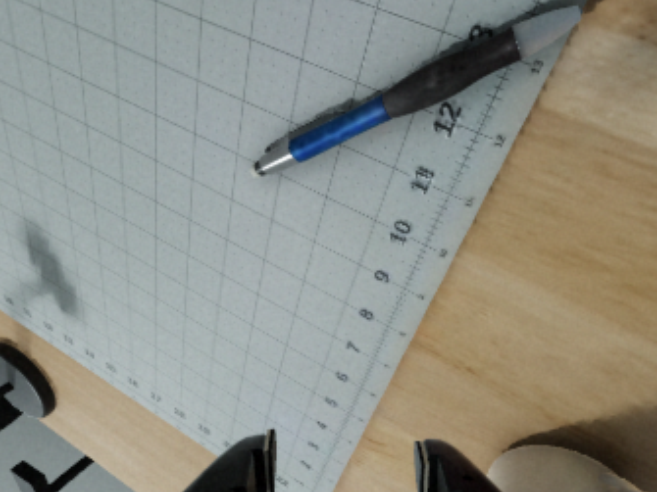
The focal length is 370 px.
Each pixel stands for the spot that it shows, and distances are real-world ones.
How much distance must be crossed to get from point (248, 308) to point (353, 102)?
0.452ft

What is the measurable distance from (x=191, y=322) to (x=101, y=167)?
0.110 meters

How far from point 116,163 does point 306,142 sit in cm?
13.8

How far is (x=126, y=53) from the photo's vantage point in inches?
7.55

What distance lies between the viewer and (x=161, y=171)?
0.214 m

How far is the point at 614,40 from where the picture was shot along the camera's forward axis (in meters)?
0.101

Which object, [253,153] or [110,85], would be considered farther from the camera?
[110,85]

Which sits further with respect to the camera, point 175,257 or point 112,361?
point 112,361

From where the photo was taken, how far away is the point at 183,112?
190 mm

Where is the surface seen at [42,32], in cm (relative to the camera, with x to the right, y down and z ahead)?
(-14.8, -11.3, 21.4)

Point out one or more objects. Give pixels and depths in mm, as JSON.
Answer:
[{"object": "blue writing utensil", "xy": [428, 89], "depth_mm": 118}]

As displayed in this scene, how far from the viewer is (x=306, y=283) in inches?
7.74

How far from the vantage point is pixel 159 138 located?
20.4 cm

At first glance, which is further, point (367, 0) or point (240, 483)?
point (367, 0)

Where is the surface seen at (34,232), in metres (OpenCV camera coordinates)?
(-0.218, -0.010, 0.307)

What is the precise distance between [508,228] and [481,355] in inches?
2.60

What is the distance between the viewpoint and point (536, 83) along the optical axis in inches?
4.43

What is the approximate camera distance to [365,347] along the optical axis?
0.195 meters
